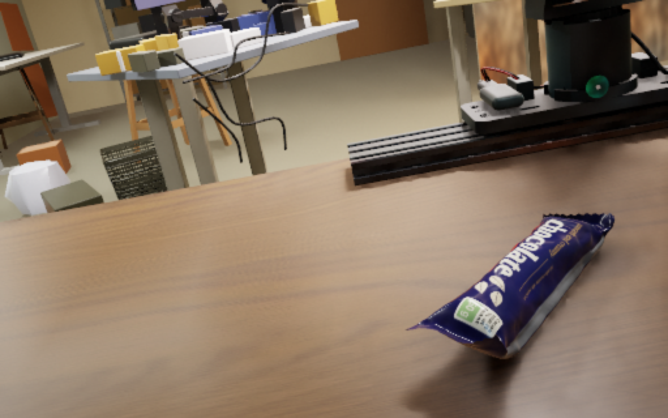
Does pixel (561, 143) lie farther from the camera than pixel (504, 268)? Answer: yep
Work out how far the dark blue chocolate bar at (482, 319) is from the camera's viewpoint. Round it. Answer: ~25 centimetres
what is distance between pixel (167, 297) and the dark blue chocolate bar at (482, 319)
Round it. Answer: ~20 centimetres
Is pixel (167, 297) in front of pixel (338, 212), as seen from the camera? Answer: yep
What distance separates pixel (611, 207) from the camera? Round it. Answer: ~38 centimetres
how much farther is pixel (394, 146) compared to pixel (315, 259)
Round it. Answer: ~13 centimetres
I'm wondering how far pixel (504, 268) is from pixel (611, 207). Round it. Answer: ~14 centimetres
